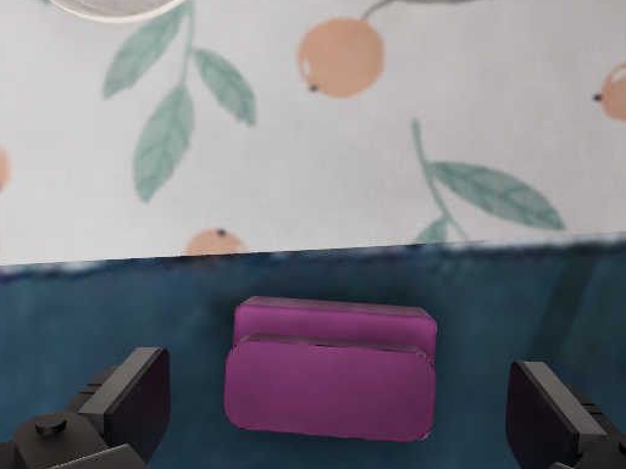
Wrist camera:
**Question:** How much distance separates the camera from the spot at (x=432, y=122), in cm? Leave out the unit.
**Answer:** 19.3

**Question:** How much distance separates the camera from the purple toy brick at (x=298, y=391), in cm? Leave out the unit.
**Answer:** 16.0

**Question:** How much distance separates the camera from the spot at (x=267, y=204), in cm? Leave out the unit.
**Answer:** 19.6

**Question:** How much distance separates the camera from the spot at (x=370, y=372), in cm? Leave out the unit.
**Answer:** 15.9

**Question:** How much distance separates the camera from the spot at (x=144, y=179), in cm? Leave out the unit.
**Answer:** 19.9

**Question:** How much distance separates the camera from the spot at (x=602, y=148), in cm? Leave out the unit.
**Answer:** 19.0

